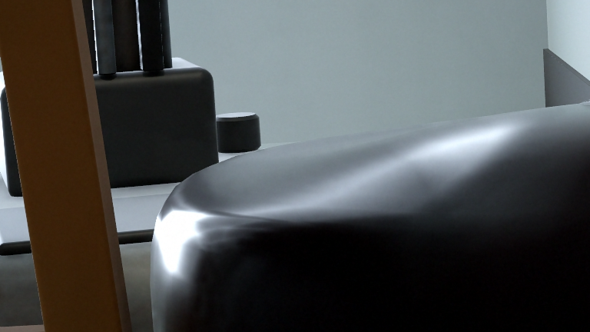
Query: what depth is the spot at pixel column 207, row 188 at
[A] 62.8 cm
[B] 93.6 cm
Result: [B]
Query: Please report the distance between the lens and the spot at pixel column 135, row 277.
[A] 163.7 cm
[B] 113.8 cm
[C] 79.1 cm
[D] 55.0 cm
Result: [B]
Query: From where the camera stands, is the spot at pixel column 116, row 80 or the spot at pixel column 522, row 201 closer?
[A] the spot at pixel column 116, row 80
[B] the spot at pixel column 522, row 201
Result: [B]
